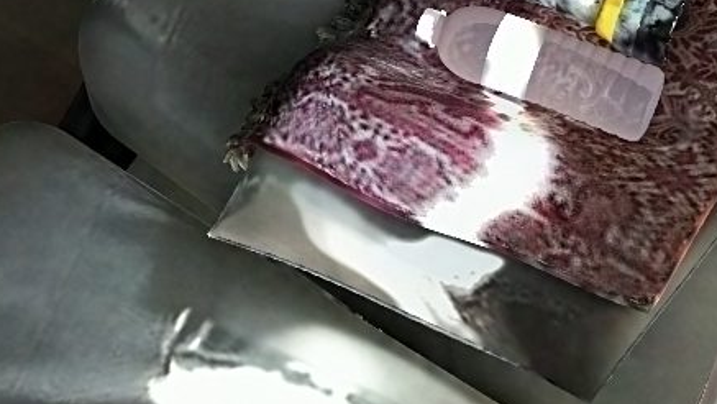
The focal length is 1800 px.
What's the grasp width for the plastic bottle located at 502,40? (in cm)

6

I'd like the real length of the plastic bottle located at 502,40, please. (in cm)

19

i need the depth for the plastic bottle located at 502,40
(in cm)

141

